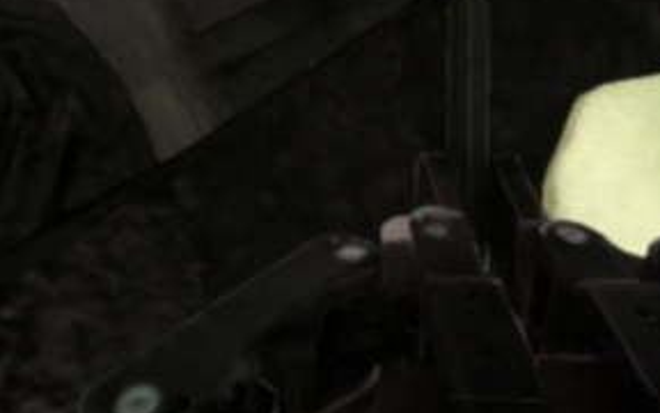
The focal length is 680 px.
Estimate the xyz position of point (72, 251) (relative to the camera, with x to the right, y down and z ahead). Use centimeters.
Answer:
(-9.3, 1.5, 24.7)

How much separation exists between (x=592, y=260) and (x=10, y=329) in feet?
0.678

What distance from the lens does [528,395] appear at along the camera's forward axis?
8.3cm

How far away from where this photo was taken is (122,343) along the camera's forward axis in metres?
0.251

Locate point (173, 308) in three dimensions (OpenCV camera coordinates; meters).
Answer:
(-0.057, 0.036, 0.252)

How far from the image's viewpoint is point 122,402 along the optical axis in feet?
0.301

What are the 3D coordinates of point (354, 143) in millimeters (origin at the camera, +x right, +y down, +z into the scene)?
(9, -24, 251)

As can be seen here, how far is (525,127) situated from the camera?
25.4 centimetres

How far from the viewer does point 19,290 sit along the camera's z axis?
24.6cm

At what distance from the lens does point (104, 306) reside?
0.249 m

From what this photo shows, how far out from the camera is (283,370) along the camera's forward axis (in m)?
0.112

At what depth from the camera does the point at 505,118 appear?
0.829 feet

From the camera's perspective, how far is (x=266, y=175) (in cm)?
25.1
